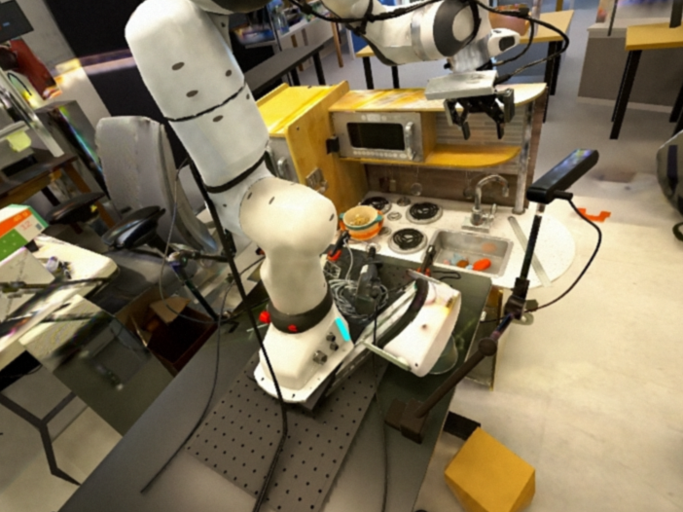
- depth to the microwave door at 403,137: 117.0 cm
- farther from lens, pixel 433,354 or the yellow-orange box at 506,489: The yellow-orange box at 506,489
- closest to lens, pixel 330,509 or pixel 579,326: Pixel 330,509
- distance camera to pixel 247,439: 72.4 cm
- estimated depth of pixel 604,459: 119.4 cm
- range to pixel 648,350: 141.7 cm
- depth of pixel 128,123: 152.5 cm
